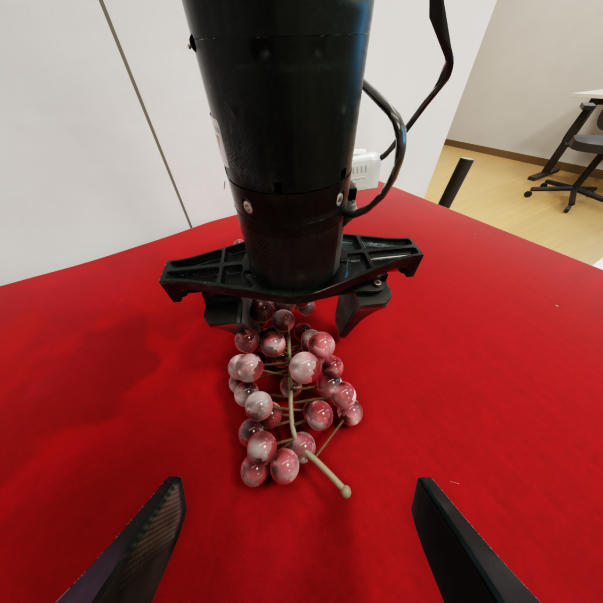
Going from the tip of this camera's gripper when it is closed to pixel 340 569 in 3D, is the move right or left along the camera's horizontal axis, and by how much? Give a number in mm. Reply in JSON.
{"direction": "right", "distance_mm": 22}

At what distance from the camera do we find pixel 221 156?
9.0 centimetres

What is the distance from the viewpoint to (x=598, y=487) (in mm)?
140

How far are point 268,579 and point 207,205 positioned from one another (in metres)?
0.436

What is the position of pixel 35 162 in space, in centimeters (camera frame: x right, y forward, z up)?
(-30.8, 26.0, 16.1)

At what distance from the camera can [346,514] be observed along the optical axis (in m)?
0.134

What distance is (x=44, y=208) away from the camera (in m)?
0.287

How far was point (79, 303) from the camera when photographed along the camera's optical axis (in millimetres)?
260

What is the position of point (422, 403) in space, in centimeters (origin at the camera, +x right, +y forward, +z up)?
(9.5, 17.7, -8.1)

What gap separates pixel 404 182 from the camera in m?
0.612

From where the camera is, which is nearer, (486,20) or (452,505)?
(452,505)

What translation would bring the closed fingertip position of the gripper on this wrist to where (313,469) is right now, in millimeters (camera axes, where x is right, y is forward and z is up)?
(9, 50, -29)

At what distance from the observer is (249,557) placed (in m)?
0.123

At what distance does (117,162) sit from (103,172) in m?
0.021

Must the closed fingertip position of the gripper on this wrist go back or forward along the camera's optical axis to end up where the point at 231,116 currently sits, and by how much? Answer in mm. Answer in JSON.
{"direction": "back", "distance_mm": 27}

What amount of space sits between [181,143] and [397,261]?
35.4cm

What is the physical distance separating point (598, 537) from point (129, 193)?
0.540 metres

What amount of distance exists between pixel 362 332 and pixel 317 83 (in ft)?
0.637

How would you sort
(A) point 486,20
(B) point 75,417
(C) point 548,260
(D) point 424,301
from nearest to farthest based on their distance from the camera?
(B) point 75,417, (D) point 424,301, (C) point 548,260, (A) point 486,20

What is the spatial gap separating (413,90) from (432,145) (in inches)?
6.62

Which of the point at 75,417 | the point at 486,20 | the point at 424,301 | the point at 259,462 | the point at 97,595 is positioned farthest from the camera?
the point at 486,20

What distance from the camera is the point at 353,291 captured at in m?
0.146

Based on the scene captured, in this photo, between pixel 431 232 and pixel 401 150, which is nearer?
pixel 401 150

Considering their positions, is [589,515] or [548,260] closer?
[589,515]

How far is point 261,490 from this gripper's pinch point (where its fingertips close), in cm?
6.2

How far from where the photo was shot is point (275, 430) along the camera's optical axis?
165 millimetres

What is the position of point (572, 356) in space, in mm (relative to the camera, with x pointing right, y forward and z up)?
(245, 203, -50)
